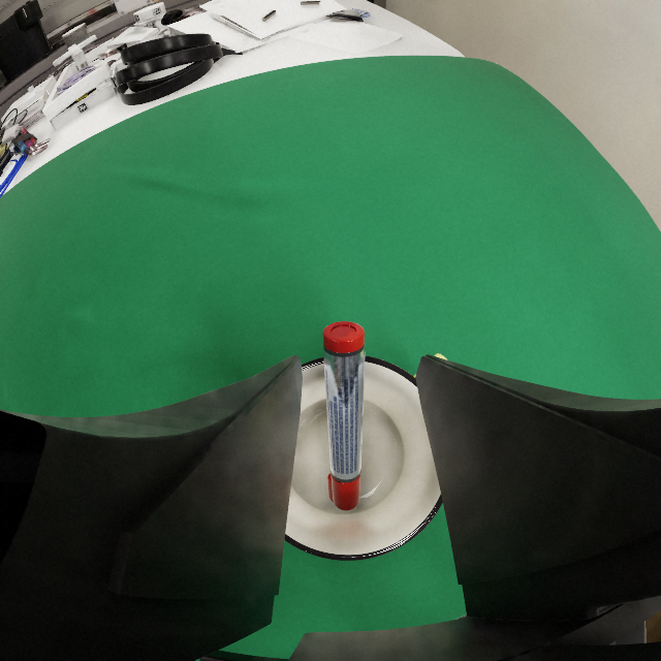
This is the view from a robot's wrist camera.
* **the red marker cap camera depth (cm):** 17.8
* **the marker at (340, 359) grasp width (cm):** 1.6
